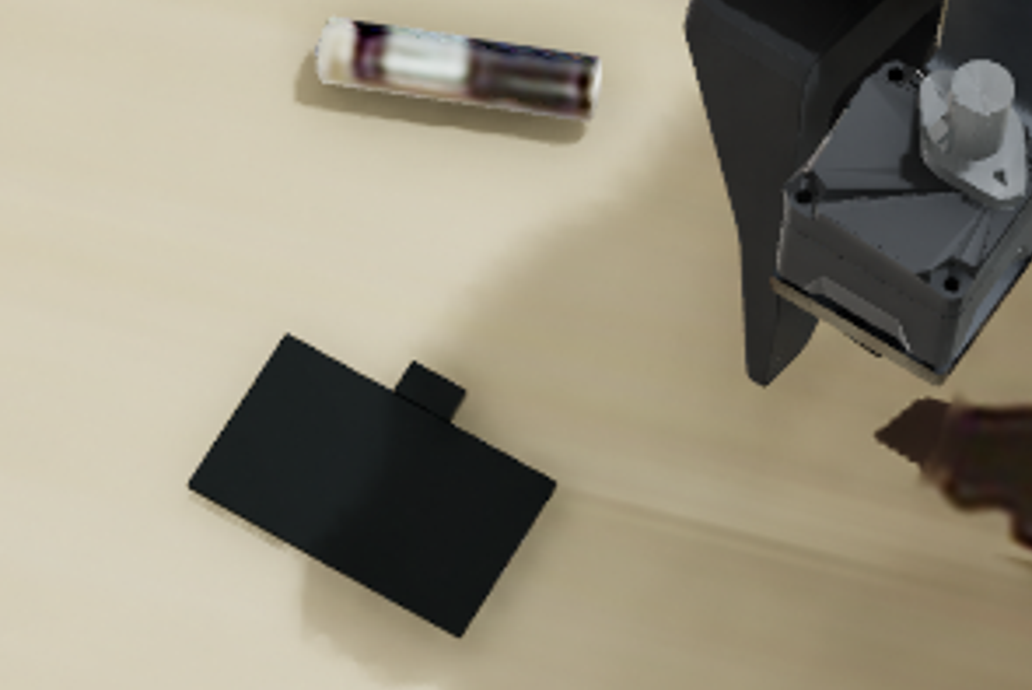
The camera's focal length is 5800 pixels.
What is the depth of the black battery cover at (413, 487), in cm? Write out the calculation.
Physical size: about 4.9 cm
Opposite edges: (244, 393), (519, 546)
Size in pixels = sqrt((519 - 244)^2 + (546 - 393)^2) = 315 px
Distance = focal length * physical size / size in pixels = 5800 * 4.9 / 315 = 90.2 cm
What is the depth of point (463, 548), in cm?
88.1
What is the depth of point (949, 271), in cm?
69.3
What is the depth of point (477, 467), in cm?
88.5
